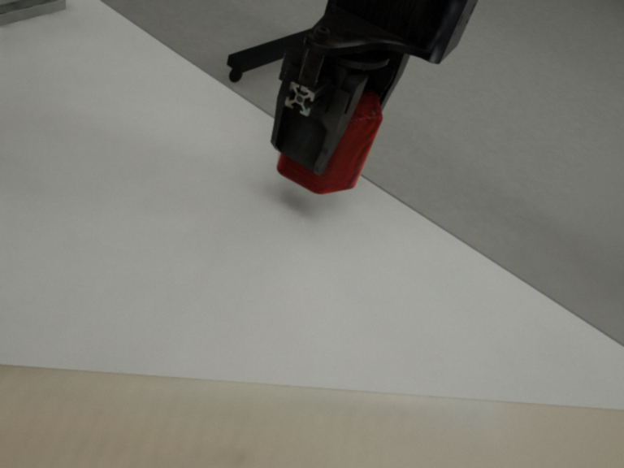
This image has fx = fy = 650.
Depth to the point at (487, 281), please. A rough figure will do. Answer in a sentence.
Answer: By my estimate, the point at (487, 281) is 32 cm from the camera.
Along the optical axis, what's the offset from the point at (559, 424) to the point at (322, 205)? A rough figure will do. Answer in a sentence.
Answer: The difference in camera distance, the point at (322, 205) minus the point at (559, 424), is 20 cm.
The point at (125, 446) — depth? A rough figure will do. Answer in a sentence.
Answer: The point at (125, 446) lies at roughly 10 cm from the camera.
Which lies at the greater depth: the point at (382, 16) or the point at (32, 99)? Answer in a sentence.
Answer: Comparing the point at (382, 16) with the point at (32, 99), the object at greater depth is the point at (32, 99).
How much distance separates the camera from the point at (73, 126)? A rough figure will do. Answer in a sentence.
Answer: By my estimate, the point at (73, 126) is 33 cm from the camera.
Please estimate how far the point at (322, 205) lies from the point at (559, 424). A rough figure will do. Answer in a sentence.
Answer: The vector from the point at (322, 205) to the point at (559, 424) has a length of 21 cm.
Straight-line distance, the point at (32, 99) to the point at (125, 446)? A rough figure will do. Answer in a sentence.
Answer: The segment joining the point at (32, 99) and the point at (125, 446) has a length of 27 cm.
